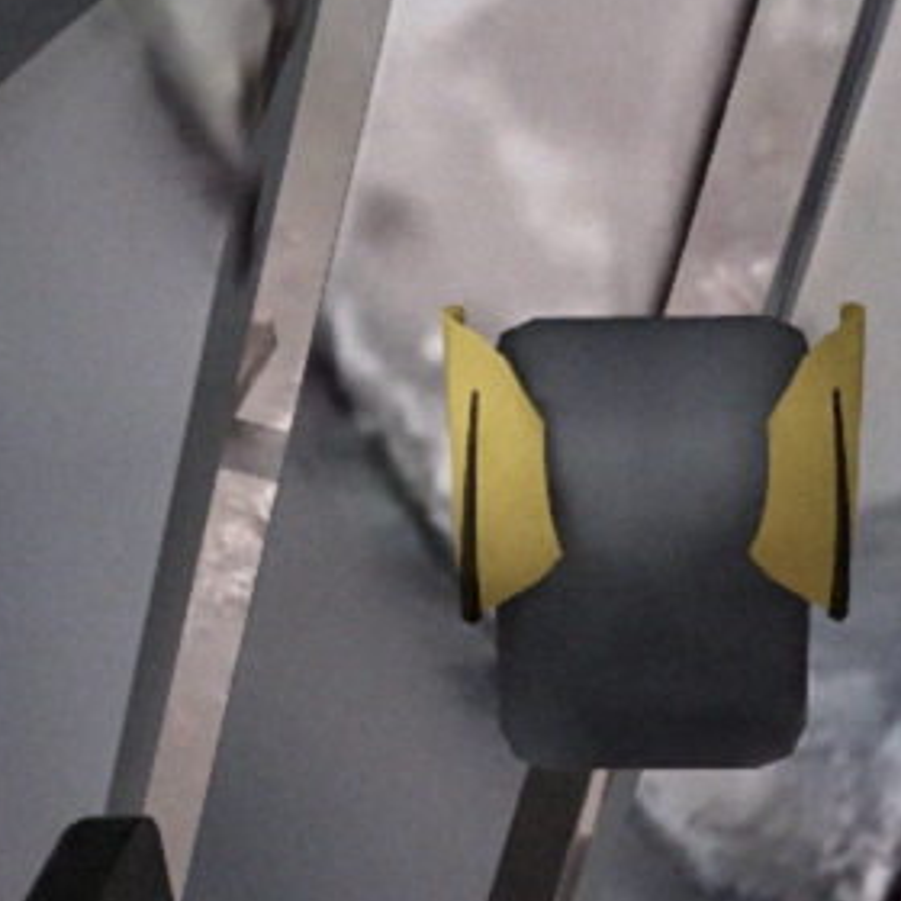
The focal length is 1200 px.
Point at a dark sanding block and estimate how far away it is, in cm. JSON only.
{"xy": [606, 432], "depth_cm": 17.8}
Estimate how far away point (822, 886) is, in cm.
21.4
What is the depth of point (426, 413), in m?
0.19
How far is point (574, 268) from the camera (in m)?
0.19
